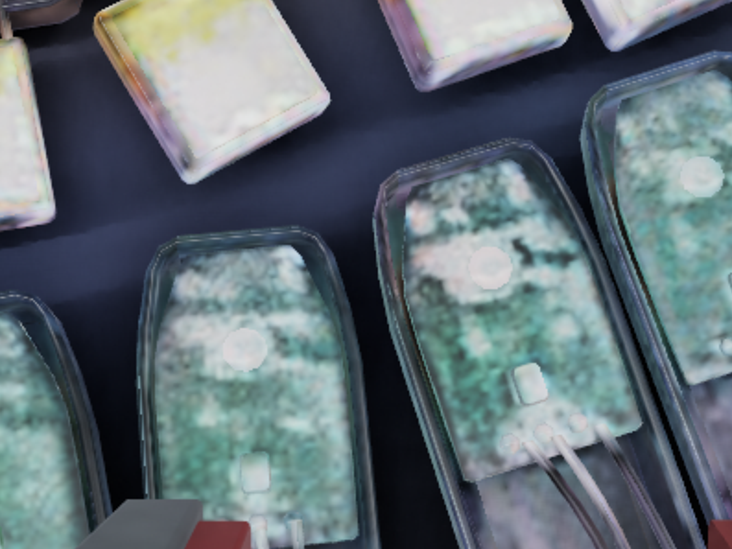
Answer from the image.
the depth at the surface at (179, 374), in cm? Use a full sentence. From where the picture was taken, the surface at (179, 374) is about 14.7 centimeters away.
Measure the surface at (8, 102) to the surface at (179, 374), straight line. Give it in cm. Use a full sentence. Taking depth into account, the surface at (8, 102) and the surface at (179, 374) are 3.0 centimeters apart.
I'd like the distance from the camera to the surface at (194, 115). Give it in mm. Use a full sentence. The surface at (194, 115) appears at a camera distance of 152 millimeters.
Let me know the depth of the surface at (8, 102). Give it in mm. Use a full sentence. Looking through the camera, the surface at (8, 102) is about 154 millimeters away.
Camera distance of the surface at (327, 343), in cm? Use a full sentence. In camera coordinates, the surface at (327, 343) has a depth of 14.8 centimeters.
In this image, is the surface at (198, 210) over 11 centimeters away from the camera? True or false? True.
